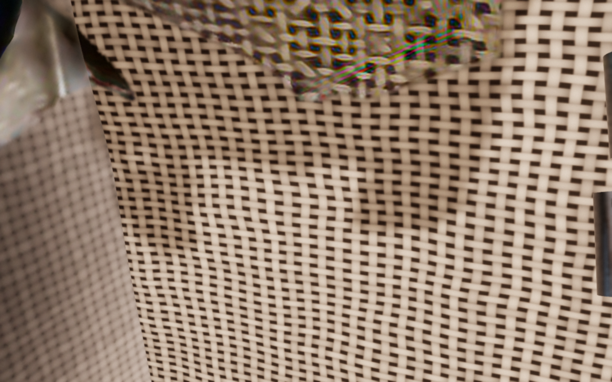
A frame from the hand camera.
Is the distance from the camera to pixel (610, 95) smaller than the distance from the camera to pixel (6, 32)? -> yep
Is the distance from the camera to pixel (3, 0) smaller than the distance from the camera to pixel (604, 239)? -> nope
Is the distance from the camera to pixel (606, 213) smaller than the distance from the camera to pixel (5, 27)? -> yep
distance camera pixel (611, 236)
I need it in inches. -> 6.9 inches
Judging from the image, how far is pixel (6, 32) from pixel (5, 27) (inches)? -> 0.1 inches
